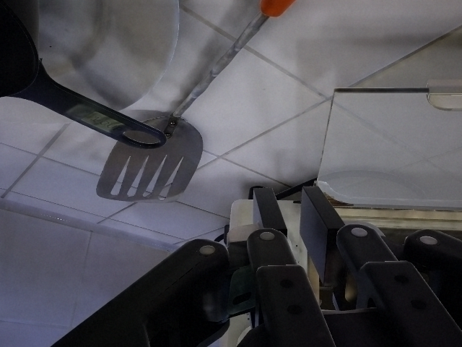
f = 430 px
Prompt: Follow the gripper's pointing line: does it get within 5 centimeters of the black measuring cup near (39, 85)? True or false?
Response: False.

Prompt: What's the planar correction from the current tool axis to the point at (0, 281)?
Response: Left by 25.5 centimeters; down by 19.4 centimeters.

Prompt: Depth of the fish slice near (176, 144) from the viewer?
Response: 30.8 centimeters.

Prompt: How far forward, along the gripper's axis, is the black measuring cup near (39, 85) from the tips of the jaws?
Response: 4.2 centimeters.

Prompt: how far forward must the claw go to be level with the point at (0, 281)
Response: 24.0 centimeters.

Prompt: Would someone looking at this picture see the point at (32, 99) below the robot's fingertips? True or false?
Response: False.

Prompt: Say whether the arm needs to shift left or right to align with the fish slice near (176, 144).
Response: Left.

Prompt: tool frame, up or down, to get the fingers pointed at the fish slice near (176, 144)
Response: Down.

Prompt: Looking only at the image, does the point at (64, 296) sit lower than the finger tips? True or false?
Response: True.

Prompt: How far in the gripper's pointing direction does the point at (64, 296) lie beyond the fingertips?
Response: 26.1 centimeters.

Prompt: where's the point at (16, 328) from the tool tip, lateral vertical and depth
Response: Left by 23.8 centimeters; down by 23.8 centimeters; forward by 21.8 centimeters.

